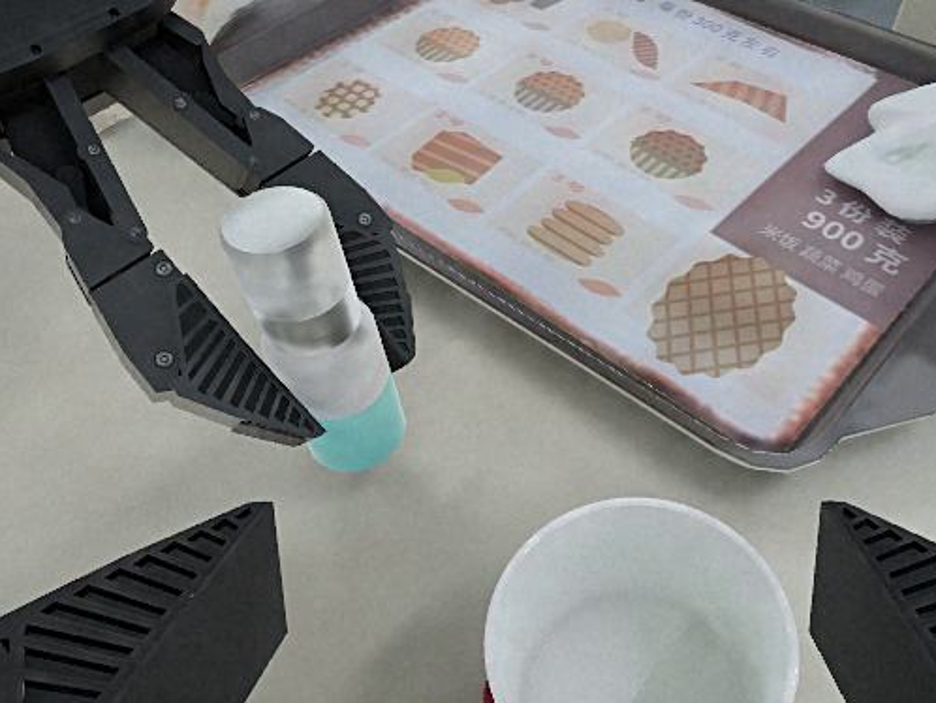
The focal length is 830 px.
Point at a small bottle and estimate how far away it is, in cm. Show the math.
Pixel: (358, 438)
Endpoints: (293, 394), (388, 363)
Size in the image = √((388 - 293)² + (394 - 363)²) = 100 px
True size ≈ 3.2 cm
Depth = focal length × true size / size in the image = 830 × 3.2 / 100 = 26.6 cm
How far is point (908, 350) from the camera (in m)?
0.321
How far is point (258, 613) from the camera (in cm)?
14.2
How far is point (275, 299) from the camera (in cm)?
23.2
